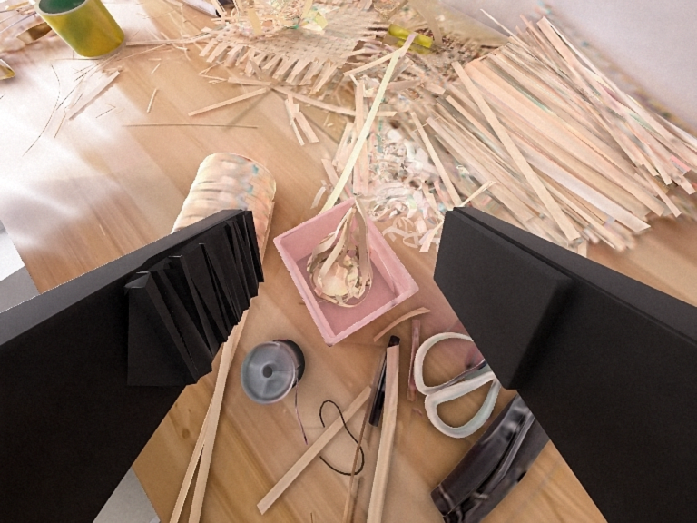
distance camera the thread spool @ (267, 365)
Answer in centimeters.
19.3 cm
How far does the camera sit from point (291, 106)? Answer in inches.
13.5 in
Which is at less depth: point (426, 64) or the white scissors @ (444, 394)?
the white scissors @ (444, 394)
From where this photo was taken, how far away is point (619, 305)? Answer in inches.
1.2 in
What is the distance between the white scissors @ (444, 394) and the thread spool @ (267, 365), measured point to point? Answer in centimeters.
16.4 cm
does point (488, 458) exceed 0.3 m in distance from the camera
nope
